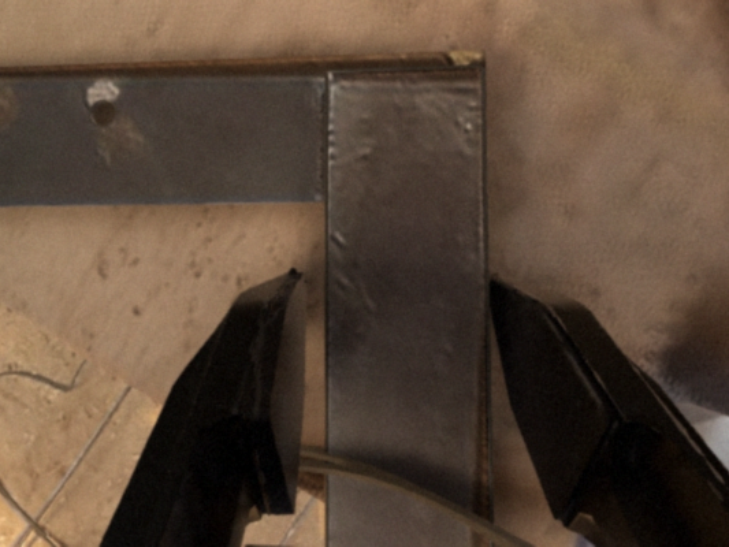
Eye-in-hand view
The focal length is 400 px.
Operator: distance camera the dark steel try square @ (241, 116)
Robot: Estimated at 3.9 inches.
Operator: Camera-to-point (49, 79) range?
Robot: 3.9 inches.
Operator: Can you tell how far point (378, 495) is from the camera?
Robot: That's 3.5 inches.
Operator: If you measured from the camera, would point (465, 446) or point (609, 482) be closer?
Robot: That's point (609, 482).
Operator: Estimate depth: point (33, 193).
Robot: About 3.9 inches from the camera.
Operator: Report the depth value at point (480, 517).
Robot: Around 3.5 inches.
